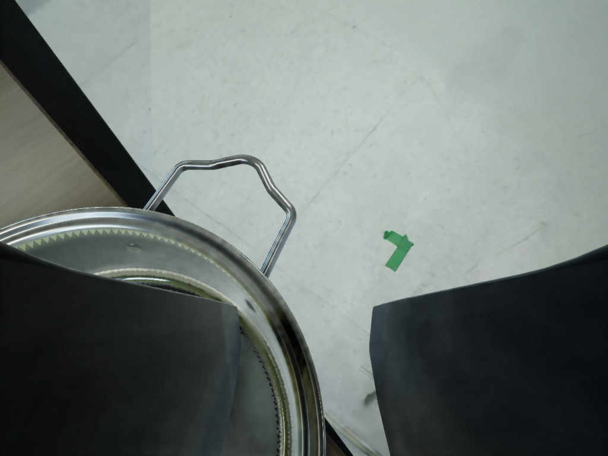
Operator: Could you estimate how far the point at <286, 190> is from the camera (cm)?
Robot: About 95.0 cm
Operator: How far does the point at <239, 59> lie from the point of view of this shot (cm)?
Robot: About 110.3 cm
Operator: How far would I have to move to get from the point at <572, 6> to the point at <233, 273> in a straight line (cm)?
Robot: About 139.2 cm
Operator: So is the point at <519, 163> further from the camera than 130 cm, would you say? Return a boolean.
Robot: False
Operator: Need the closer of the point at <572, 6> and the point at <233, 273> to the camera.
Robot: The point at <233, 273>
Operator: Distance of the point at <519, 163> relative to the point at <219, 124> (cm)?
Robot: About 65.2 cm
